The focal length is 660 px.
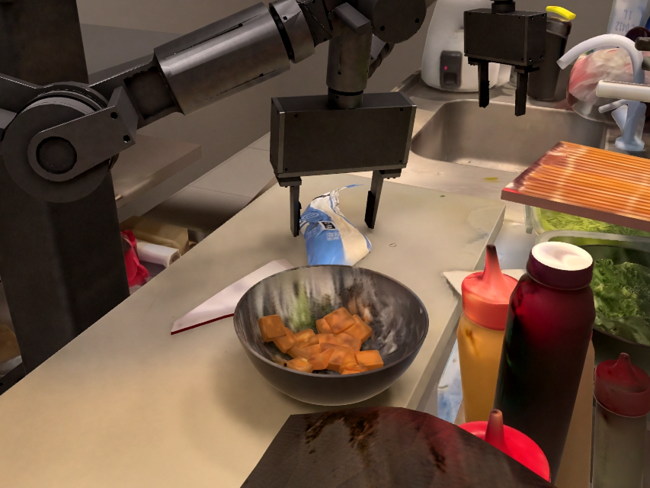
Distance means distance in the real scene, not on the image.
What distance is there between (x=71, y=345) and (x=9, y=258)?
1.571 feet

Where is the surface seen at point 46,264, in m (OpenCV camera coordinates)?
(-0.432, 0.033, 1.020)

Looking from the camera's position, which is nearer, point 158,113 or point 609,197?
point 609,197

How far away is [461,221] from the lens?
903mm

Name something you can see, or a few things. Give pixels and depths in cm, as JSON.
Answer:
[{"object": "orange-brown slatted board", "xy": [558, 174], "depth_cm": 46.7}, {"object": "dark mixing bowl", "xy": [390, 325], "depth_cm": 63.4}]

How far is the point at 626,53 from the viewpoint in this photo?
1396 mm

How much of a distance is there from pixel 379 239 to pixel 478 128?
2.706 ft

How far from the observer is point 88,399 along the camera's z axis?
58.2 centimetres

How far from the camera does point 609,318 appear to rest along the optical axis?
0.551 m

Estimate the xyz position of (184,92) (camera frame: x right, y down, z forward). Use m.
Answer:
(-0.130, -0.140, 0.609)

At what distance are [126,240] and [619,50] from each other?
57.76 inches

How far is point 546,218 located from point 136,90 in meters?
0.555

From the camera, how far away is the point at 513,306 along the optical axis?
1.183 feet

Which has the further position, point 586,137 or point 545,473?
point 586,137

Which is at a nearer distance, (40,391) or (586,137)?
(40,391)

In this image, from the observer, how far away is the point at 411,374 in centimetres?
61.8

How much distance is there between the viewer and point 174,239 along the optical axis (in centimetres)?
222.6

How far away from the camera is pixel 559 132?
1.505 m
